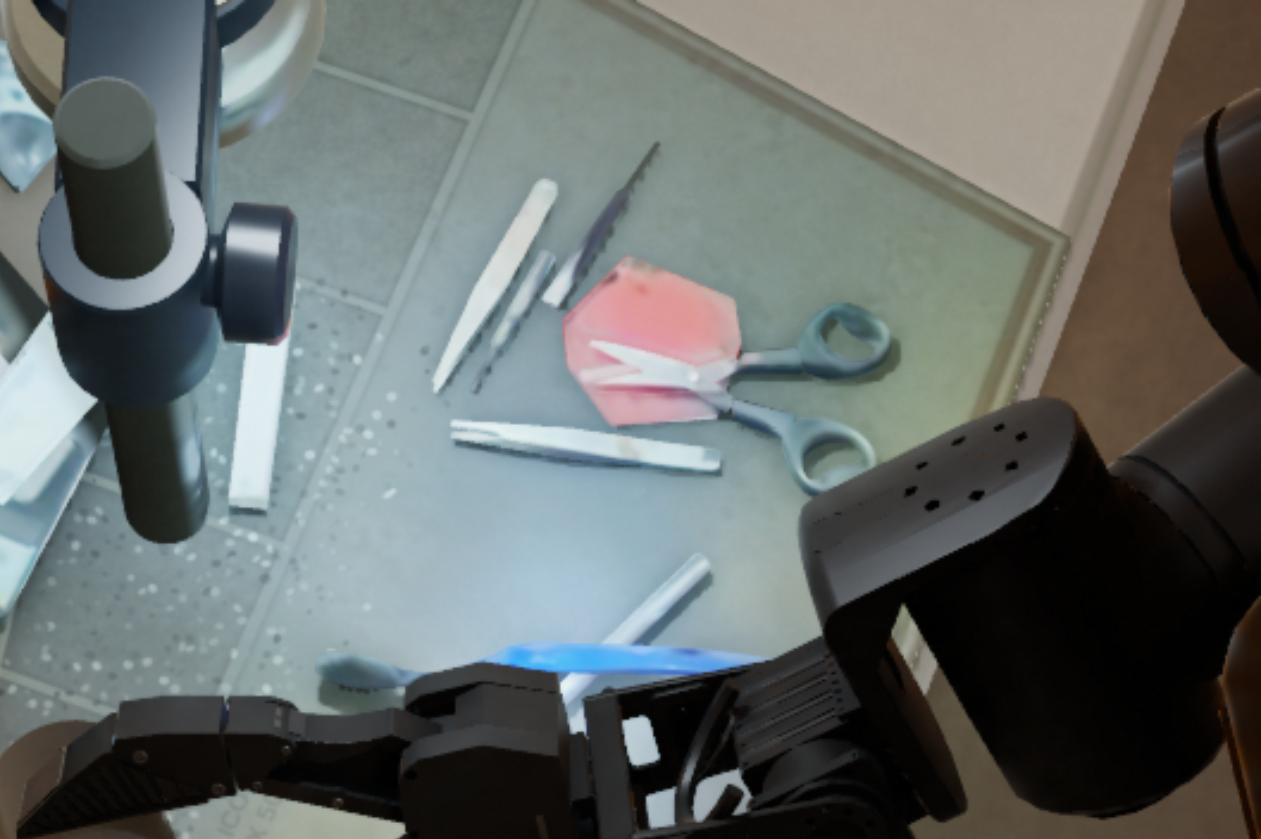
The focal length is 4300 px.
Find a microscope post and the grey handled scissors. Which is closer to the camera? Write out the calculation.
Microscope post: pixel (103, 187), depth ~ 132.6 cm
Grey handled scissors: pixel (649, 382), depth ~ 159.2 cm
Depths: 132.6 < 159.2
Closer: microscope post
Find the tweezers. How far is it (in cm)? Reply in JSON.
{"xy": [461, 334], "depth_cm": 160.0}
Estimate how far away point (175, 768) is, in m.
1.392
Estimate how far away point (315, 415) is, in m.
1.598
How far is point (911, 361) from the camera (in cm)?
160.0
